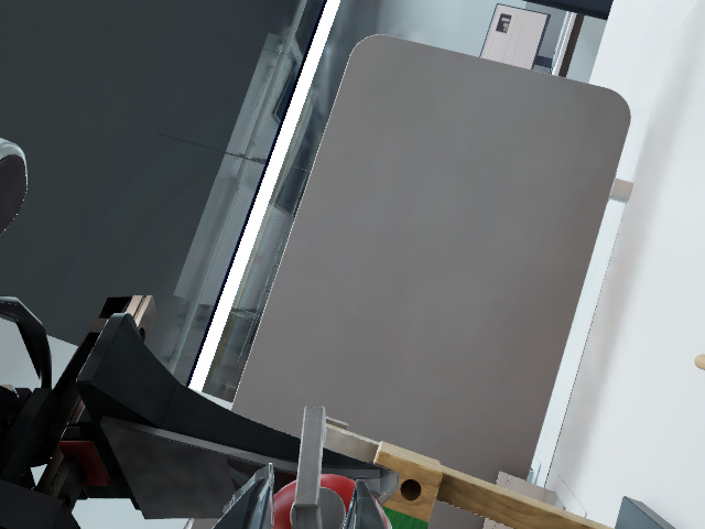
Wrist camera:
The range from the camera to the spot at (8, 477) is 5 in.
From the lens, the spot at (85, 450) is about 6 in away.
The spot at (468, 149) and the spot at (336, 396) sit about 12 in from each other.
